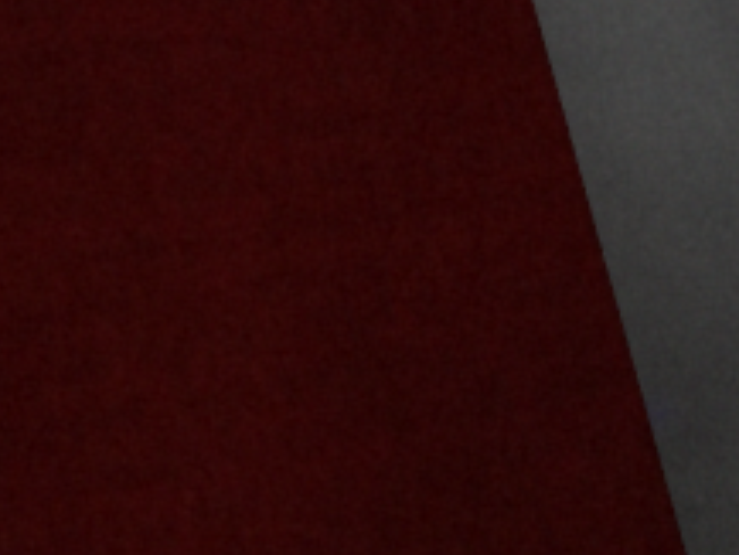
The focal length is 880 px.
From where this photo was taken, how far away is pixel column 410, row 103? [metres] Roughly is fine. approximately 0.09 m
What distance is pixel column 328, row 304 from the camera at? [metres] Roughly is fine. approximately 0.08 m
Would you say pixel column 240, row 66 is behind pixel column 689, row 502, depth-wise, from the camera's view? no
